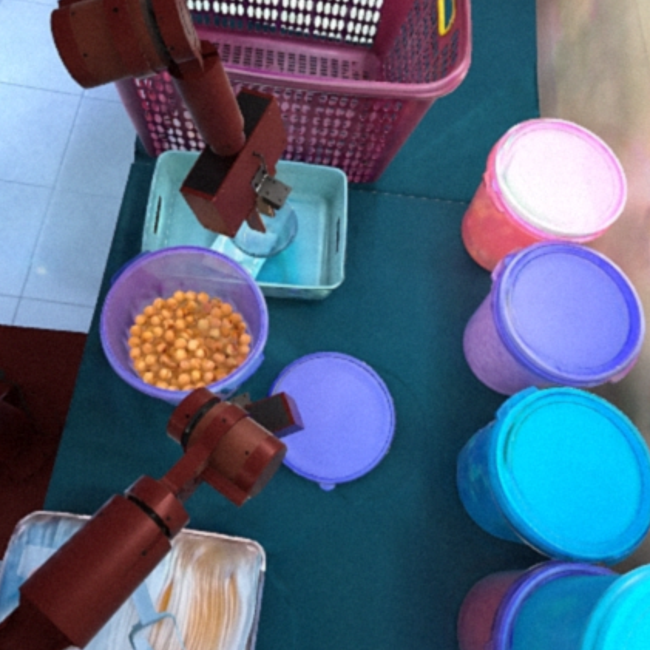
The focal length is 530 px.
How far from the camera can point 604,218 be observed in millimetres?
823

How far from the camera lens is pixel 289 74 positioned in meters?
0.724

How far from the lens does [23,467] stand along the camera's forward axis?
123.3cm

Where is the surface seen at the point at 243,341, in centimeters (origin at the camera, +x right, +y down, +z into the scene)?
(-12.5, 2.6, 79.9)

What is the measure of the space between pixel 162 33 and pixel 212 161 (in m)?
0.154

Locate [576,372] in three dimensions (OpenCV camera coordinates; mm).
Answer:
(334, 64, 724)

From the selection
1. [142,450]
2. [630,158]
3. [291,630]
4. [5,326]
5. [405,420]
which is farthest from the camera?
[5,326]

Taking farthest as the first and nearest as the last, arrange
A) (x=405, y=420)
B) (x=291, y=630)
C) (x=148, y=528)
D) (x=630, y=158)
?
(x=630, y=158)
(x=405, y=420)
(x=291, y=630)
(x=148, y=528)

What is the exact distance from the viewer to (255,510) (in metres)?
0.777

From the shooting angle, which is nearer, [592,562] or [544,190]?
[592,562]

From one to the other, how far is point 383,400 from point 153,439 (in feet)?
1.193

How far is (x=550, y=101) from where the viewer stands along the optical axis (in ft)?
4.139

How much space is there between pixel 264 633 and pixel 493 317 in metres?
0.541

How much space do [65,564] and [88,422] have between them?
0.443 metres

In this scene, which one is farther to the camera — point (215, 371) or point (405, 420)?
point (405, 420)

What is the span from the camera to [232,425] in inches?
18.59

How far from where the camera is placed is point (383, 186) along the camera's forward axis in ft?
3.410

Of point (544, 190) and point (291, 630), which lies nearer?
point (291, 630)

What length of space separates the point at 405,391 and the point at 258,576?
36.5cm

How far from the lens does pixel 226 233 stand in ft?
1.963

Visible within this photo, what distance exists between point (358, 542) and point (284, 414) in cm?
27.6

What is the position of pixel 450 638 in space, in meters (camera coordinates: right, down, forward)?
(0.176, 0.446, 0.755)

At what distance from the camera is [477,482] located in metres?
0.737
